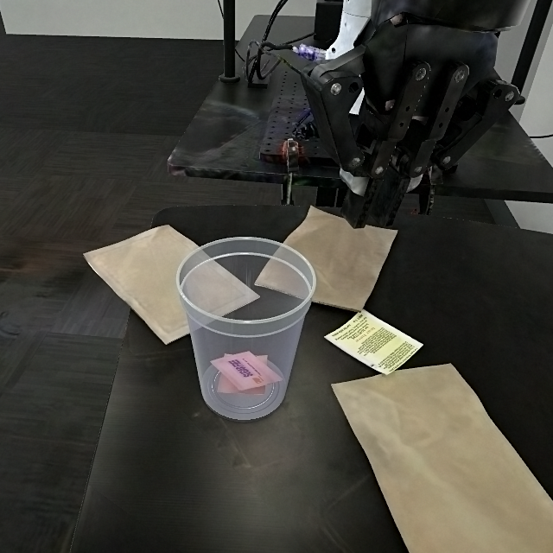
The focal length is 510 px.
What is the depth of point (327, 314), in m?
0.473
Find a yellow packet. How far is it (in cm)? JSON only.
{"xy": [360, 345], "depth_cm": 43.6}
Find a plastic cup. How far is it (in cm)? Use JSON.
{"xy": [223, 299], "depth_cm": 39.3}
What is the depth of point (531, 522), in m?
0.317
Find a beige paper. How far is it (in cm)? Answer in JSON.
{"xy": [435, 448], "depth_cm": 35.9}
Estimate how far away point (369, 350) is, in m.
0.430
